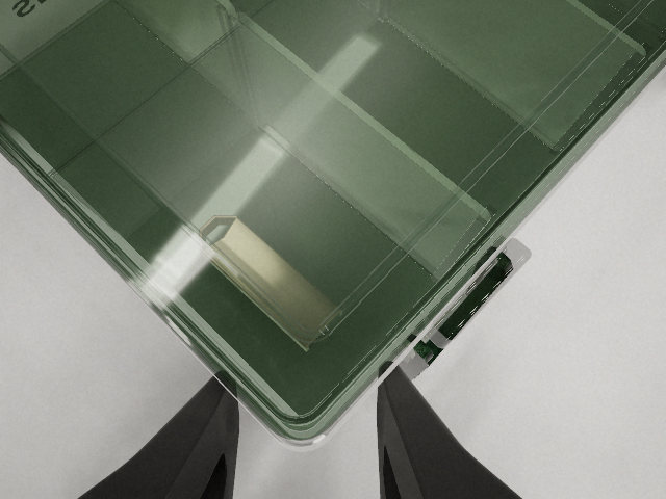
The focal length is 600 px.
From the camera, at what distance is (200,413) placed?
0.091m

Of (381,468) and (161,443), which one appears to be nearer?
(161,443)

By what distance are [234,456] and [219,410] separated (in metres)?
0.020

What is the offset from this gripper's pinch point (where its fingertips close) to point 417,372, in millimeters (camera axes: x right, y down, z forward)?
(22, -3, 5)

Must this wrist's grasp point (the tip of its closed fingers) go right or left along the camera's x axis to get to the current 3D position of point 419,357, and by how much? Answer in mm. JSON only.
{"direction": "right", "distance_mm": 21}

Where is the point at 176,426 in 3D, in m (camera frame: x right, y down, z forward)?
(-0.023, 0.026, 0.086)

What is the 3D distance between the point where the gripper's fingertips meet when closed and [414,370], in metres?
0.022

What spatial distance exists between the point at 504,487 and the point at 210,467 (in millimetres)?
45

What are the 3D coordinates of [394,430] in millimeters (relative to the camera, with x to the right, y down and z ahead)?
(9, 26, 84)

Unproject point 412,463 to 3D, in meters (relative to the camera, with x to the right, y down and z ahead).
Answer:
(0.010, 0.026, 0.072)

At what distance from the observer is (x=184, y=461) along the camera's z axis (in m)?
0.077

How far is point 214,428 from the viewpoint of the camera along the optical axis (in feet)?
0.302

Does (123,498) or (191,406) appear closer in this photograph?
(123,498)

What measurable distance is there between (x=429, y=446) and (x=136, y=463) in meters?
0.037

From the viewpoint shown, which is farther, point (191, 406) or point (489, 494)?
point (191, 406)

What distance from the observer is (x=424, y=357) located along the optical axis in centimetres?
10.7

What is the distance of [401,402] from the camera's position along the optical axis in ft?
0.290

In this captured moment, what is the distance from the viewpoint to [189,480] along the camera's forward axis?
0.260ft

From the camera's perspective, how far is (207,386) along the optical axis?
0.101 meters

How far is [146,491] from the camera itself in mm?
70

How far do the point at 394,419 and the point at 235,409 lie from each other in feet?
0.127

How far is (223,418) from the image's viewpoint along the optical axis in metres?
0.099
